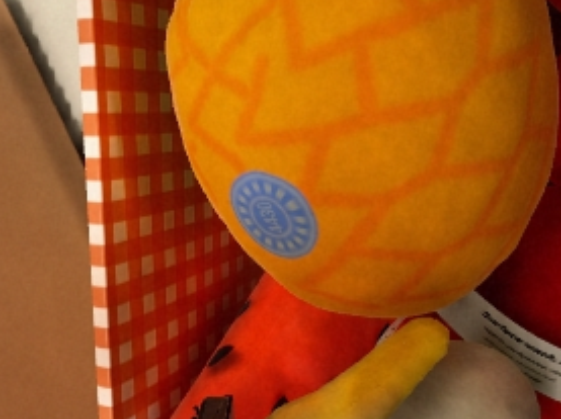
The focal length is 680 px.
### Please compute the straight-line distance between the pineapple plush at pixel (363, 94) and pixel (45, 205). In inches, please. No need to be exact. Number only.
7

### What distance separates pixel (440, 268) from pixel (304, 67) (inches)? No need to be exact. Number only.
2

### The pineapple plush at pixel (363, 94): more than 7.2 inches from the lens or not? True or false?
False.

